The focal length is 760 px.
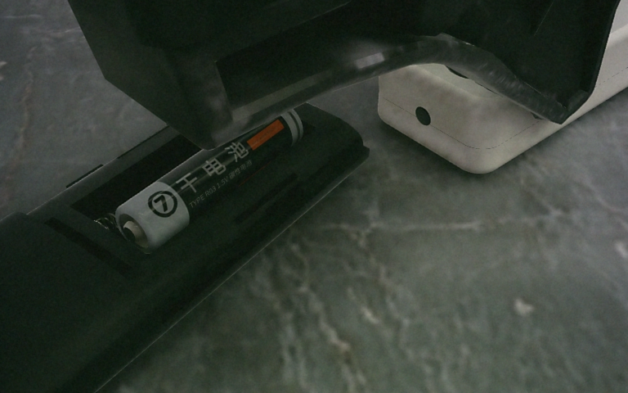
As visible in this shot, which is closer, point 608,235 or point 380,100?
point 608,235

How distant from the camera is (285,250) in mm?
149

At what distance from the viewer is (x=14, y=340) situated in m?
0.114

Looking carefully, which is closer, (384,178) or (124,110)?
(384,178)

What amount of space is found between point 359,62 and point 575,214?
90mm

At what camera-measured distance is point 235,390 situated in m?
0.124

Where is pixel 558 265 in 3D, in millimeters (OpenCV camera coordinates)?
(46, 13, 143)

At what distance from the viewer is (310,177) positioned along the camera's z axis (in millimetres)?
149

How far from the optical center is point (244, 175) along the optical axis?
145mm

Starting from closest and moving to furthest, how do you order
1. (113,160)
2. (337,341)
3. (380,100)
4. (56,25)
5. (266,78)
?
(266,78) < (337,341) < (113,160) < (380,100) < (56,25)

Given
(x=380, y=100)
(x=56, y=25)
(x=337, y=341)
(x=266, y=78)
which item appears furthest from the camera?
(x=56, y=25)

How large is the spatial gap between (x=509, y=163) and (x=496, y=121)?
16 mm

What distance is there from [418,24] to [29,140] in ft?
0.401

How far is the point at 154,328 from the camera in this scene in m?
0.123

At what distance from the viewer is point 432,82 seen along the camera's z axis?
0.161 metres

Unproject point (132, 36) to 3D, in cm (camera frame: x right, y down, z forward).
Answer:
(-1.5, -1.3, 6.3)

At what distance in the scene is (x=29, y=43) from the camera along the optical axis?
0.222 m

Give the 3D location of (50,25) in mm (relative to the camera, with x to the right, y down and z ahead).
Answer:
(-80, -52, 230)

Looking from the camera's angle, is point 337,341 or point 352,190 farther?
point 352,190

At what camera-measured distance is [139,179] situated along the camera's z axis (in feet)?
0.499

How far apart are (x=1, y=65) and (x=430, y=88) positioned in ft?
0.406

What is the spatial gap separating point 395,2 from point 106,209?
0.080m

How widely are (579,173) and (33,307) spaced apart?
114mm
